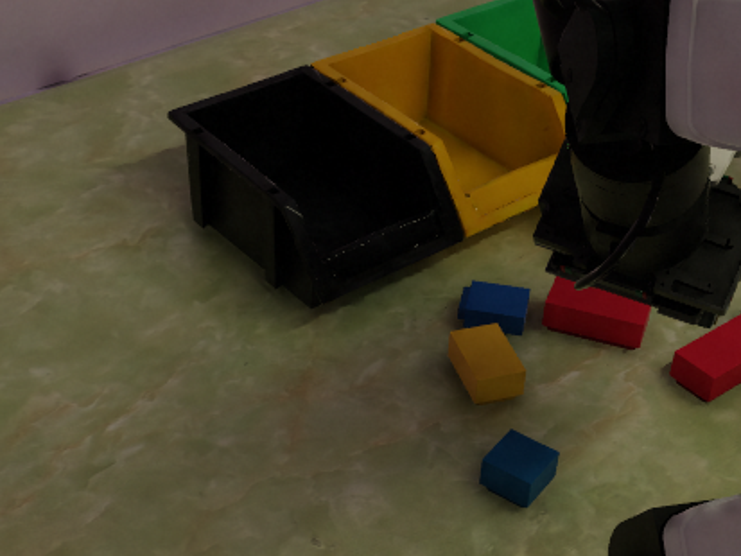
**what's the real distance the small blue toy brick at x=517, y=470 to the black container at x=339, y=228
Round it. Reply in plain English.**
The small blue toy brick at x=517, y=470 and the black container at x=339, y=228 are 28 centimeters apart.

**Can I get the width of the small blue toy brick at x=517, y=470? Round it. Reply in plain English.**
The real width of the small blue toy brick at x=517, y=470 is roughly 4 centimeters.

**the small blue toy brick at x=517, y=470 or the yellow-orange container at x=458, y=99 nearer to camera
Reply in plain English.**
Comparing the small blue toy brick at x=517, y=470 with the yellow-orange container at x=458, y=99, the nearer to the camera is the small blue toy brick.

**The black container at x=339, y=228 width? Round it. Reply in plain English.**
The breadth of the black container at x=339, y=228 is about 17 centimeters.

